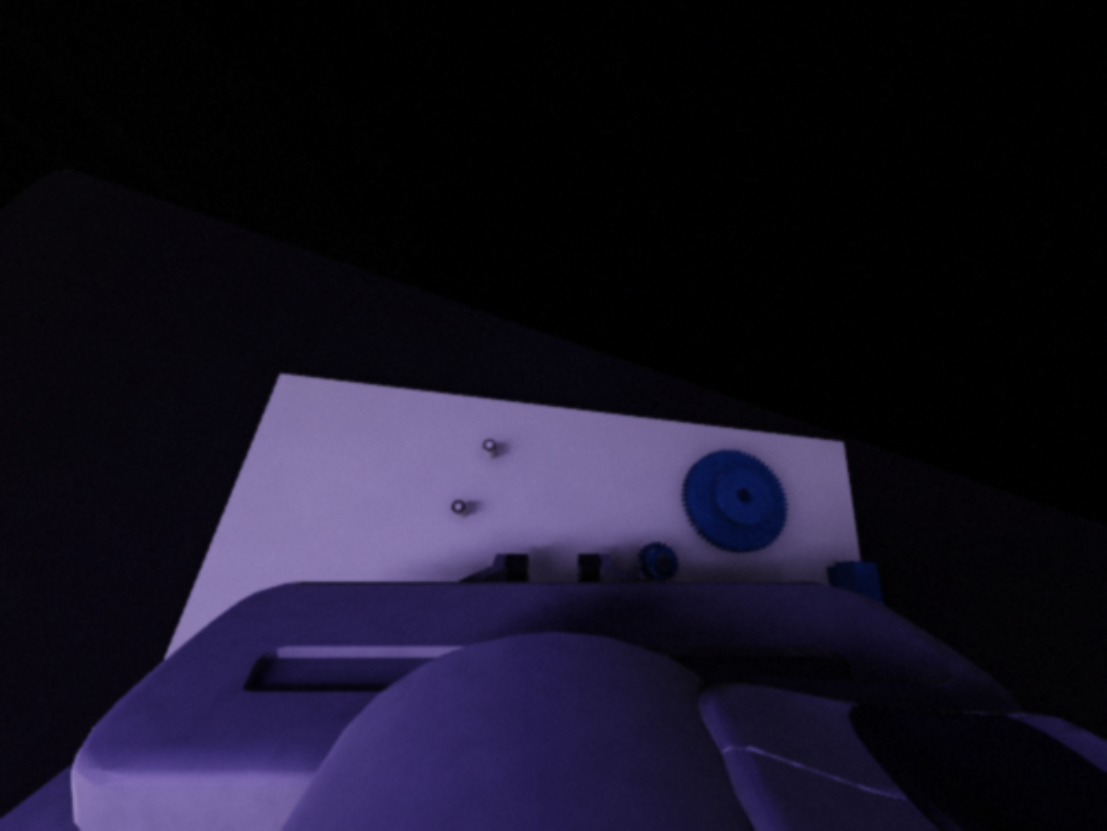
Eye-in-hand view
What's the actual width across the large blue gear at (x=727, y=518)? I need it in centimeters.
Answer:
I'd say 6.1 centimeters.
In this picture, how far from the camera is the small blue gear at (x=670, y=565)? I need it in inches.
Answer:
I'd estimate 9.0 inches.
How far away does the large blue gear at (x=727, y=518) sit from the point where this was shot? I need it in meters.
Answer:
0.240 meters or so.
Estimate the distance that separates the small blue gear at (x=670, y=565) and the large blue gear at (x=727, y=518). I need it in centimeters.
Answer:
About 4.5 centimeters, straight-line.
